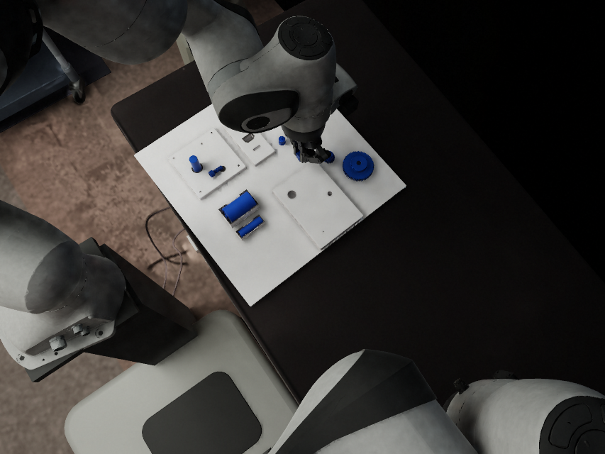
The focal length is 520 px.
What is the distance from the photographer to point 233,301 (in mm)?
962

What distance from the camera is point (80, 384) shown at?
1.657 meters

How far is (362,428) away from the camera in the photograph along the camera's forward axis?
0.318 meters

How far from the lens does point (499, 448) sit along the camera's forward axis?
32.2 centimetres

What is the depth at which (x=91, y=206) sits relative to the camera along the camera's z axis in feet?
6.023

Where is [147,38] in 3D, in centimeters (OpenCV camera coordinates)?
(-14.2, -17.4, 48.8)

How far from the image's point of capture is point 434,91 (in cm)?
109.9

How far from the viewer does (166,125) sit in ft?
3.513

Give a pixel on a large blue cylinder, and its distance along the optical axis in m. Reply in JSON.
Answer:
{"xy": [240, 206], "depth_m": 0.977}

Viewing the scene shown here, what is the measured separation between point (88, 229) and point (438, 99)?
1274 millimetres

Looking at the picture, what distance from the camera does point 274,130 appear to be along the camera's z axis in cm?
106.1

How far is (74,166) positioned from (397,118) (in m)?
1.283

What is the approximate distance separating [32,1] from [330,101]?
45.7 centimetres

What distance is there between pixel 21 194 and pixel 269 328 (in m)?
1.315

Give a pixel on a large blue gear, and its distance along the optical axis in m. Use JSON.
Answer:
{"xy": [359, 162], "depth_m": 1.028}

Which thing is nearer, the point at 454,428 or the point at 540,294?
the point at 454,428

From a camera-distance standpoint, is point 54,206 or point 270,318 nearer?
point 270,318

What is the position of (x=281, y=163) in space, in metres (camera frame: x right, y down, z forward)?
(-0.040, -0.126, 1.040)

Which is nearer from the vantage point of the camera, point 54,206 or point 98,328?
point 98,328
